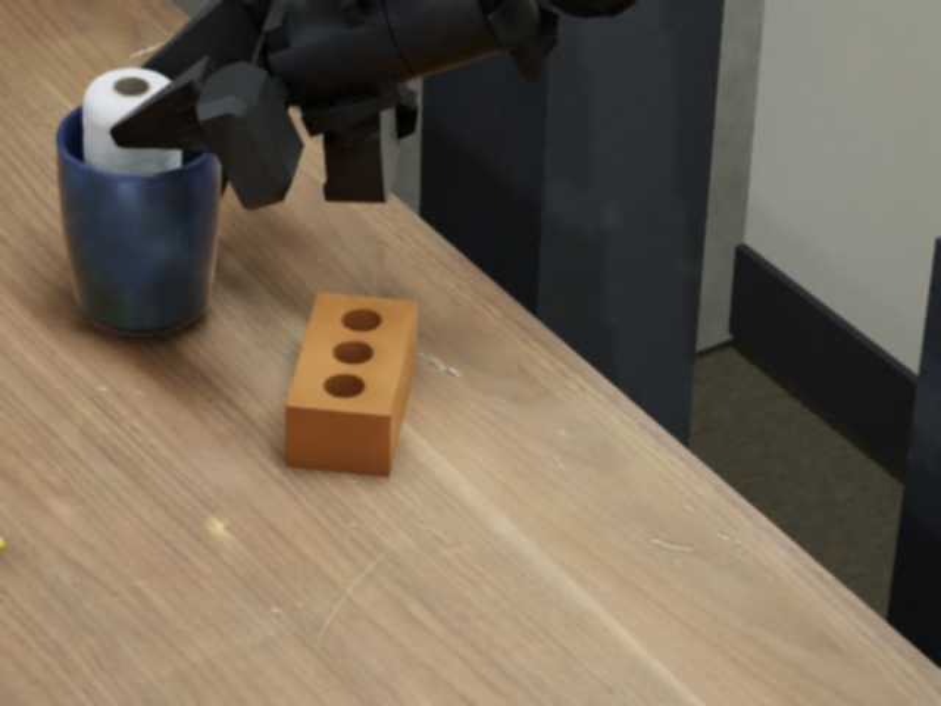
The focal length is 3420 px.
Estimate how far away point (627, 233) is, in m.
2.28
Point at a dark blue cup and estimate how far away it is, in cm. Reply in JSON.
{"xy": [146, 239], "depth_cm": 172.8}
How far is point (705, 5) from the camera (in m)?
2.21
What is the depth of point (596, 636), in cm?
159.4
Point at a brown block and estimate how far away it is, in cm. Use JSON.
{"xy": [346, 428], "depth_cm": 167.2}
